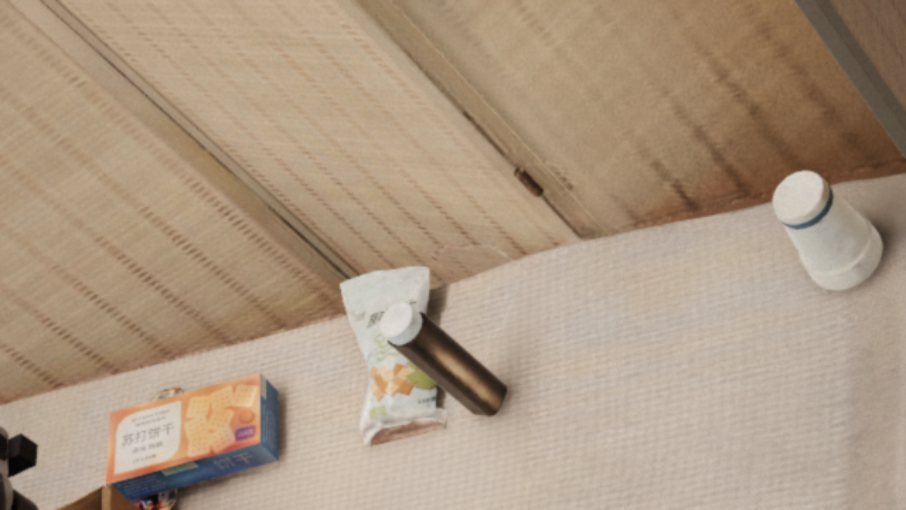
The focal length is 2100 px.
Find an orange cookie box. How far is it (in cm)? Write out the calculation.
Position in the image: (231, 411)
Opposite edges: (107, 460), (278, 414)
Apparent size = √((278 − 107)² + (460 − 414)²) = 177 px
Real size ≈ 20.5 cm
Depth = focal length × real size ÷ apparent size = 2100 × 20.5 ÷ 177 = 243.2 cm
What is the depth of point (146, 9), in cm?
222.5
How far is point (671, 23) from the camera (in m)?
2.139
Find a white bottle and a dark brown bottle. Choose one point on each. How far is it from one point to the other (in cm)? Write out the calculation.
White bottle: at (821, 245), depth ≈ 195.9 cm
Dark brown bottle: at (438, 361), depth ≈ 208.7 cm
Gap in the image plane ≈ 37.7 cm
Depth gap = 208.7 − 195.9 = 12.8 cm
Straight-line distance = √(gap in the image plane² + depth gap²) = √(37.7² + 12.8²) = 39.8 cm
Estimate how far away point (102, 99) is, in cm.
244.1
